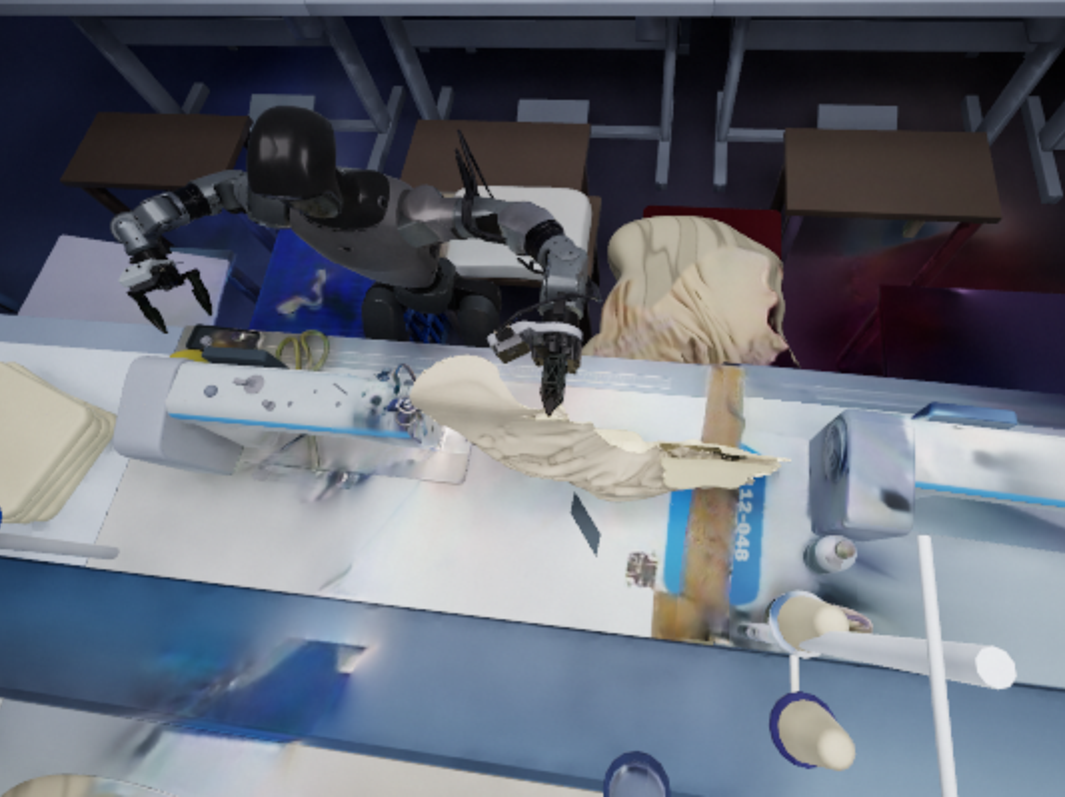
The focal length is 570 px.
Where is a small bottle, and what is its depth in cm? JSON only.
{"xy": [824, 552], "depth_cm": 89.5}
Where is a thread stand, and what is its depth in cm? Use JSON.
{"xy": [808, 632], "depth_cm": 62.1}
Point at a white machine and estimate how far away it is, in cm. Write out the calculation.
Position in the image: (322, 412)
Opposite edges: (302, 433), (309, 371)
Apparent size = √((309 - 302)² + (433 - 371)²) = 62 px
Real size ≈ 10.5 cm
Distance from the camera = focal length × real size / apparent size = 570 × 10.5 / 62 = 96.5 cm
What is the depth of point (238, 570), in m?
1.069
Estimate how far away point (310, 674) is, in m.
1.041
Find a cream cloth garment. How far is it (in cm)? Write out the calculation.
Position in the image: (526, 448)
Opposite edges: (413, 386), (718, 487)
Apparent size = √((718 - 413)² + (487 - 386)²) = 321 px
Real size ≈ 46.4 cm
Distance from the camera = focal length × real size / apparent size = 570 × 46.4 / 321 = 82.4 cm
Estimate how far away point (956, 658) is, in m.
0.369
